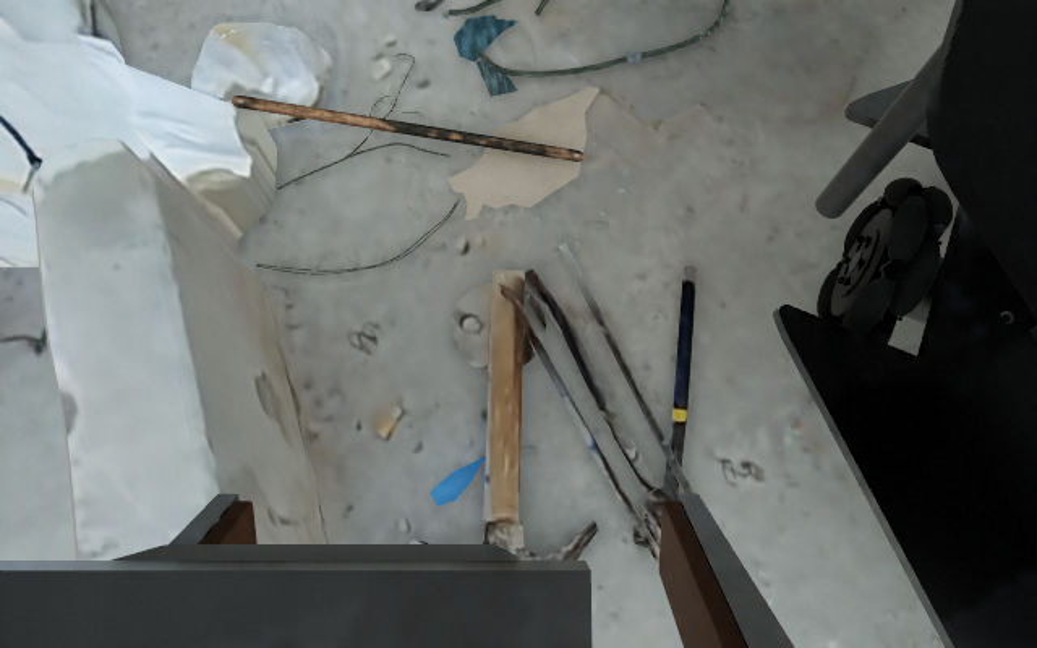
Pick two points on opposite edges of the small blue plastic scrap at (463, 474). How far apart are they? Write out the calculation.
True size ≈ 4.7 cm
Opposite edges: (436, 502), (480, 458)
Apparent size = √((480 - 436)² + (502 - 458)²) = 62 px
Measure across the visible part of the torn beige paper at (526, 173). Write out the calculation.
True size ≈ 11.8 cm
Opposite edges: (452, 189), (579, 162)
Apparent size = √((579 - 452)² + (189 - 162)²) = 130 px
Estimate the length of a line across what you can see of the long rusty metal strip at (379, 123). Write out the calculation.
True size ≈ 31.1 cm
Opposite edges: (231, 100), (584, 156)
Apparent size = √((584 - 231)² + (156 - 100)²) = 357 px
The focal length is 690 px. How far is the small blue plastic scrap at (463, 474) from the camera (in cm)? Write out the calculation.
Distance = focal length × true size / apparent size = 690 × 4.7 / 62 = 52.3 cm
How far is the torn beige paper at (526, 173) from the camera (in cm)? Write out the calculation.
Distance = focal length × true size / apparent size = 690 × 11.8 / 130 = 62.6 cm
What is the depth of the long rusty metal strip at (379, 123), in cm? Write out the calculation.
Distance = focal length × true size / apparent size = 690 × 31.1 / 357 = 60.1 cm
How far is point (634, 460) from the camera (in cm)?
52.7
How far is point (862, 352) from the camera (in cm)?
43.6
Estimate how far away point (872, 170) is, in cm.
41.1
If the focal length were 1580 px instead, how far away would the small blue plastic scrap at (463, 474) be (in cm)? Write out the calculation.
Distance = focal length × true size / apparent size = 1580 × 4.7 / 62 = 119.8 cm
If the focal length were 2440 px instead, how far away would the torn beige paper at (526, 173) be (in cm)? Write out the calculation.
Distance = focal length × true size / apparent size = 2440 × 11.8 / 130 = 221.5 cm
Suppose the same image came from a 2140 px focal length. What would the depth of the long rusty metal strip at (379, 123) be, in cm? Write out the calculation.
Distance = focal length × true size / apparent size = 2140 × 31.1 / 357 = 186.4 cm
